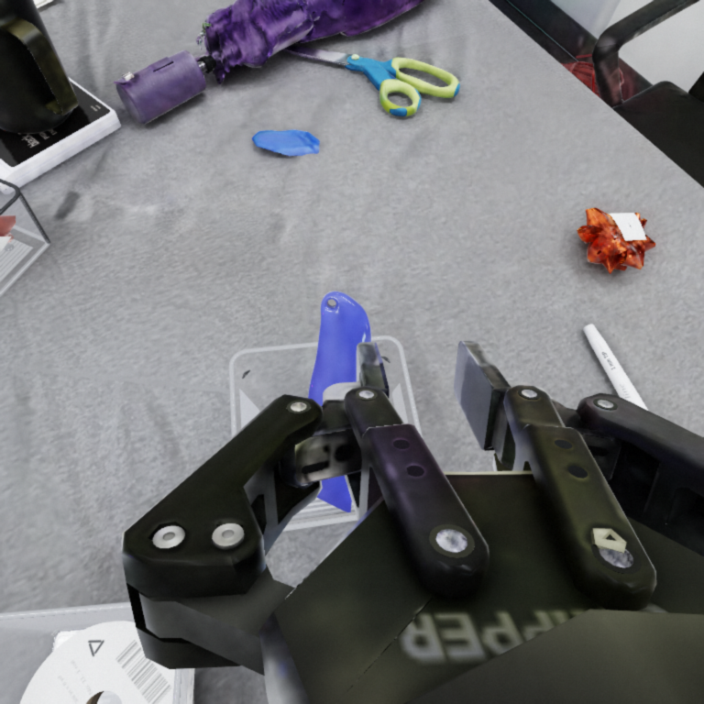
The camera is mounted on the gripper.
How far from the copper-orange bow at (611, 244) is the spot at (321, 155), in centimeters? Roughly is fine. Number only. 27
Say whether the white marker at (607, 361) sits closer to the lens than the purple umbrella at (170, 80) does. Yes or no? yes
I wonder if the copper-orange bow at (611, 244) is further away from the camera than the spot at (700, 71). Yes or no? no
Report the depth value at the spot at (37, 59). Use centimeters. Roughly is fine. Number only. 34
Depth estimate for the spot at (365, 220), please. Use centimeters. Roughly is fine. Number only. 42
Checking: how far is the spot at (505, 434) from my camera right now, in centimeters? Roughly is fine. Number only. 13
